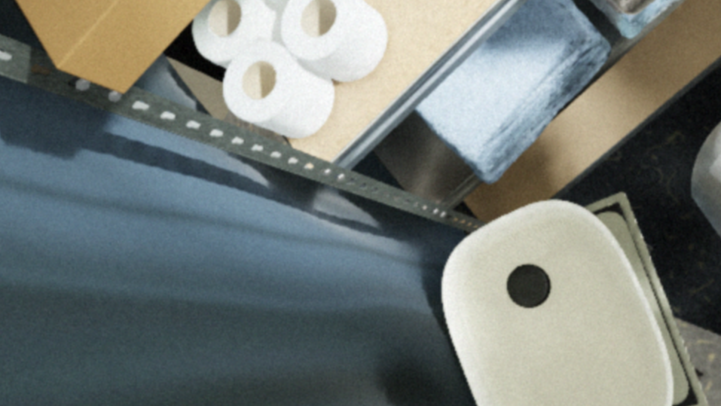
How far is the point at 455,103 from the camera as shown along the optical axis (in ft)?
3.913

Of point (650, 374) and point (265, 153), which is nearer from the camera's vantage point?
point (265, 153)

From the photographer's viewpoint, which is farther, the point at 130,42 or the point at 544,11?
the point at 544,11

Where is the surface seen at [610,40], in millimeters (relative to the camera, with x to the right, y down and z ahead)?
(405, -263, 1332)

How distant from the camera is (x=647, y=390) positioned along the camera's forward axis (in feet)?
4.525

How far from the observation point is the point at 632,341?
1.406 meters

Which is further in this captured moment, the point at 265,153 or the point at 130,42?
the point at 265,153

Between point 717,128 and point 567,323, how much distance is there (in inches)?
38.64

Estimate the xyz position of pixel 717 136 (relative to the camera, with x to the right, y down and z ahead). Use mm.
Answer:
(223, -42, 514)

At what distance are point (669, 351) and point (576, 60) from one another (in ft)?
1.760

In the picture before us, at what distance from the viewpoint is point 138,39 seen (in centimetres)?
61.8

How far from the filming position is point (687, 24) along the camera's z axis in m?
1.696

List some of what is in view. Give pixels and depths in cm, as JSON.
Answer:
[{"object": "toilet roll", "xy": [274, 91], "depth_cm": 99.7}, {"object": "off-white open container", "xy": [537, 368], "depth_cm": 147.0}]

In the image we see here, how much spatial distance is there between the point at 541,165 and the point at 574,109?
0.458ft

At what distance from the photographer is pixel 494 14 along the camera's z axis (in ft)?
3.285

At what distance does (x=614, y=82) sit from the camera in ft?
5.725

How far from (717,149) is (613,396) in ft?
3.260

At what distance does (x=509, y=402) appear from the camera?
1377 mm
